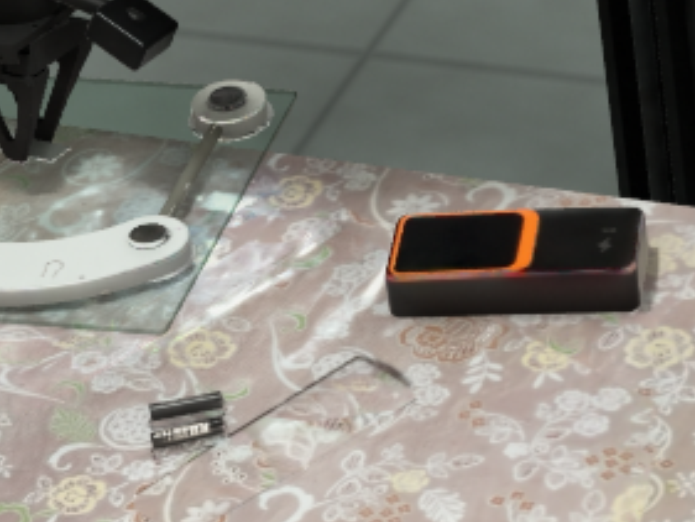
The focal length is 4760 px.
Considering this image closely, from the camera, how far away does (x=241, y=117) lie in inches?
118.77

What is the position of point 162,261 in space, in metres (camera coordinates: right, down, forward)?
(-0.113, 0.000, 2.897)

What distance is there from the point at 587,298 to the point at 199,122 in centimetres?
33.6

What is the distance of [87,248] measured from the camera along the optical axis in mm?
2916

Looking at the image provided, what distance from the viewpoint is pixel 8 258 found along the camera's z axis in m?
2.918

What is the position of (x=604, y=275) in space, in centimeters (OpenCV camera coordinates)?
(15.1, 0.9, 280.5)

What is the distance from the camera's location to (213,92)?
3.038 meters

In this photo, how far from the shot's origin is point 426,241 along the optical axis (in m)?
2.853

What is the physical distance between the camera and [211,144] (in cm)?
300.3

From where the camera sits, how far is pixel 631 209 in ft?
9.357

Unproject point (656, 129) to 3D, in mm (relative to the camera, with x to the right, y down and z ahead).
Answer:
(215, -91, 3317)

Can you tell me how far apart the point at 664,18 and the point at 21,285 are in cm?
56.5

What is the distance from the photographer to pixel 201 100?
303.9cm

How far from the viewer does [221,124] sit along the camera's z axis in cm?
301.8
